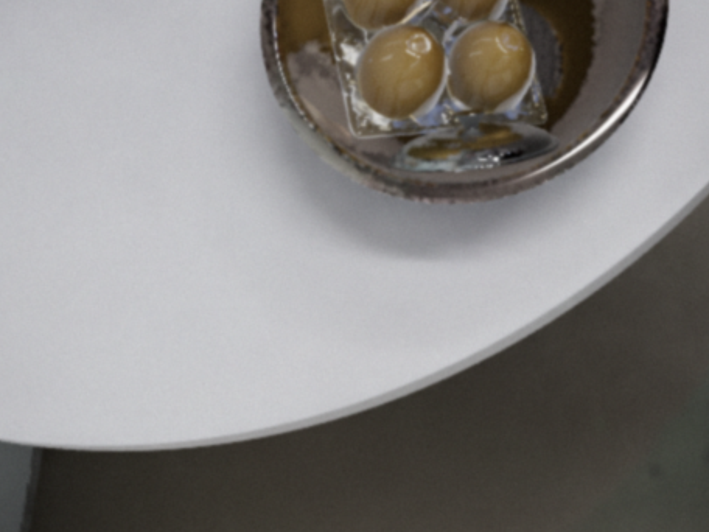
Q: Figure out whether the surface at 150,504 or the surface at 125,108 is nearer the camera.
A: The surface at 125,108.
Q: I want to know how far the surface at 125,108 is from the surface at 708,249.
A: ~0.83 metres.
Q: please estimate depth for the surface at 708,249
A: ~1.37 metres.
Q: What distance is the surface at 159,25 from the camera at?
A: ~0.74 metres.
